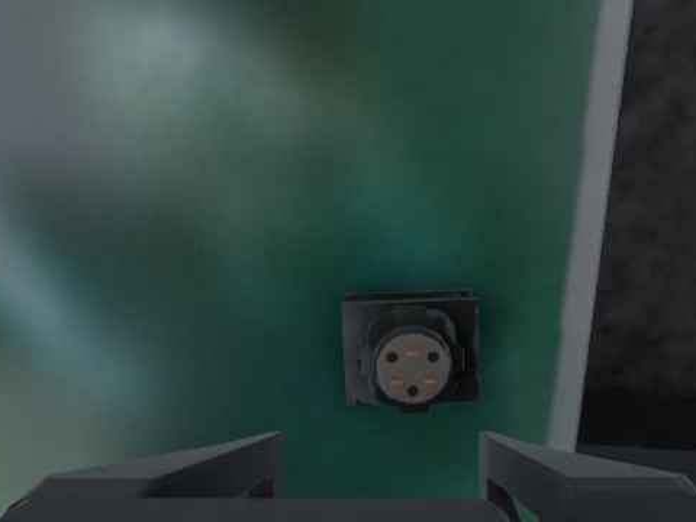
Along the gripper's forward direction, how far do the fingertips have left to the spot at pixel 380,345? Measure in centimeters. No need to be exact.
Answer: 5 centimeters
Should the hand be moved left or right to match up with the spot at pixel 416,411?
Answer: right
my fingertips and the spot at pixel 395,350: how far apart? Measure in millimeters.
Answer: 48 millimeters
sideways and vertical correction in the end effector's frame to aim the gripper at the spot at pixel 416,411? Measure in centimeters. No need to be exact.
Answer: right: 1 centimeter, down: 1 centimeter
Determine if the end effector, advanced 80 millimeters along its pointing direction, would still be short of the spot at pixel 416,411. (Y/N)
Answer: N
